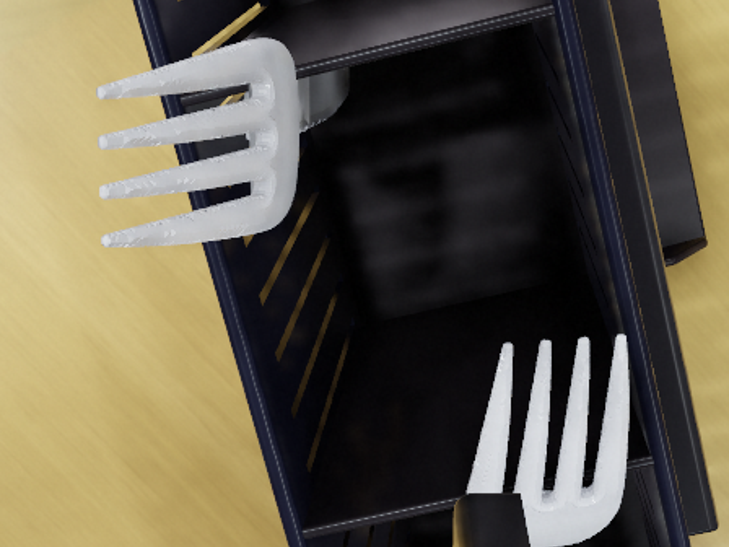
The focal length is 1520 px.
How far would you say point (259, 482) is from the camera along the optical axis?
1.183ft

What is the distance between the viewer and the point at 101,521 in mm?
365

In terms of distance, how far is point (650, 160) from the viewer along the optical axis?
327 mm

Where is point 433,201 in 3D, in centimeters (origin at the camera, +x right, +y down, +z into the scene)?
(1.5, -1.5, 32.4)

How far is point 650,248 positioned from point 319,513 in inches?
2.66

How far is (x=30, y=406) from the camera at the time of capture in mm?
358

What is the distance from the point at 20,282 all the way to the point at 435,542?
11.1 centimetres

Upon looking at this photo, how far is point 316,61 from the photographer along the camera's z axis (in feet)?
0.719

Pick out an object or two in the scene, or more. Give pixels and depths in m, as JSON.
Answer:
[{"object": "white fork", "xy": [264, 65], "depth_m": 0.189}]

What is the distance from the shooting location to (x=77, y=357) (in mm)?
354

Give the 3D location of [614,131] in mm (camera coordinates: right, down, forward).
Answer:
(39, -22, 238)

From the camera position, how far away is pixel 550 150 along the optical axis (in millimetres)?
320

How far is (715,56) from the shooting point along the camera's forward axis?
1.073ft
